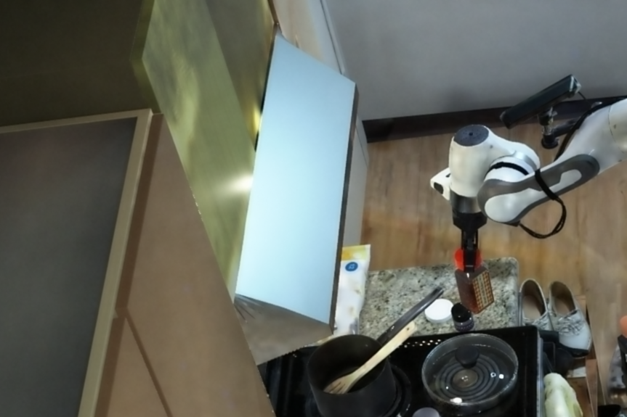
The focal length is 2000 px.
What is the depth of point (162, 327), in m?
2.887
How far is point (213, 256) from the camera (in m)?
3.195
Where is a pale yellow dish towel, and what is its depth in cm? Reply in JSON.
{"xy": [565, 405], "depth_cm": 428.8}
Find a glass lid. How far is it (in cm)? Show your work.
Pixel: (467, 356)
Edge pixels: (422, 373), (517, 373)
Size in the image = 517 - 422 = 95 px
Actual size ~ 20.5 cm
Depth = focal length * actual size / size in the image = 2000 * 20.5 / 95 = 431.6 cm
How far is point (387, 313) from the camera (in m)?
4.590
